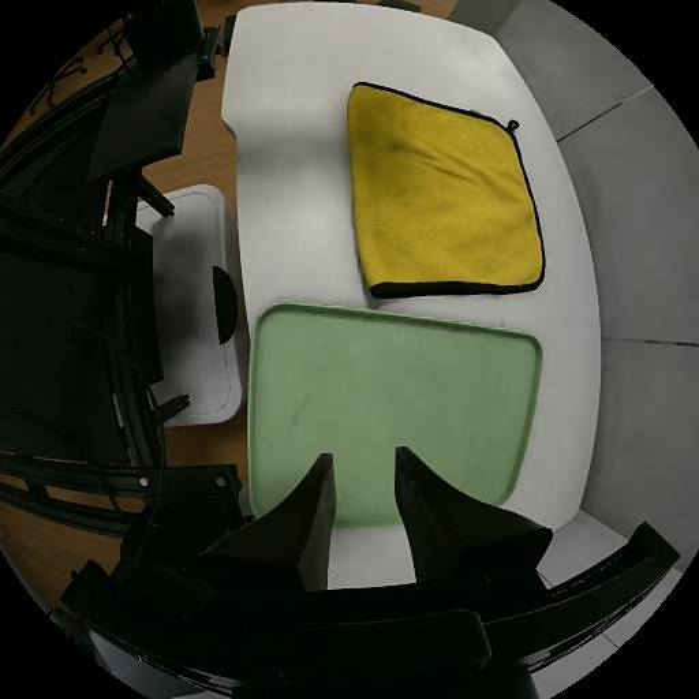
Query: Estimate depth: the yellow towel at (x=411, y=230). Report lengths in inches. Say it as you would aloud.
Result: Eleven inches
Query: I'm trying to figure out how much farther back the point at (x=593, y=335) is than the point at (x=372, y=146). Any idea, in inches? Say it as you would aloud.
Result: Four inches
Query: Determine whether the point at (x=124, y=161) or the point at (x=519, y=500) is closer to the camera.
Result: The point at (x=124, y=161)
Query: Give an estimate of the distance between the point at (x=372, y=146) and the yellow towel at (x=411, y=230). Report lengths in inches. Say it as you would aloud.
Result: Five inches
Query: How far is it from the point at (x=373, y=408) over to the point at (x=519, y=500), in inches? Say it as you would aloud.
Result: Thirteen inches
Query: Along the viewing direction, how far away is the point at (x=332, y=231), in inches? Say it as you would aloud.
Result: Eleven inches
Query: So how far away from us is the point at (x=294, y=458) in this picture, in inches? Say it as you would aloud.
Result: Eleven inches
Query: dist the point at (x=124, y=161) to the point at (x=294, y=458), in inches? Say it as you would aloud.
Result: Fifteen inches
